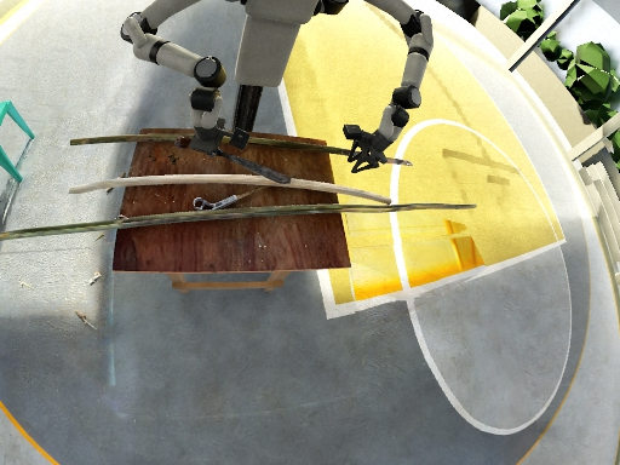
**Question:** Is the long green bamboo pole located at <356, 207> in excess of 22 inches from the lens? (yes/no)
**Answer:** Yes

**Question:** Please report the distance between the lens and the machete located at <254, 166>. (in inches) Answer in a sentence.
**Answer:** The machete located at <254, 166> is at a depth of 29.4 inches.

**Question:** Which is at a greater distance from the camera, the saw located at <223, 202> or point <210, 361>? Answer in a sentence.
**Answer:** Of the saw located at <223, 202> and point <210, 361>, the one sitting further away is point <210, 361>.

**Question:** Compared with the long pale pole located at <178, 181>, is the green chair located at <26, 128> closer to the camera? (yes/no)
**Answer:** No

**Question:** Checking: how far is point <196, 343> from my camera right now (inches)? Answer in a sentence.
**Answer:** Relative to the camera, point <196, 343> sits at a depth of 45.4 inches.

**Question:** distance camera point <365, 202>
(in inches) Answer in a sentence.
**Answer:** From the viewpoint of this photo, point <365, 202> is 72.5 inches away.

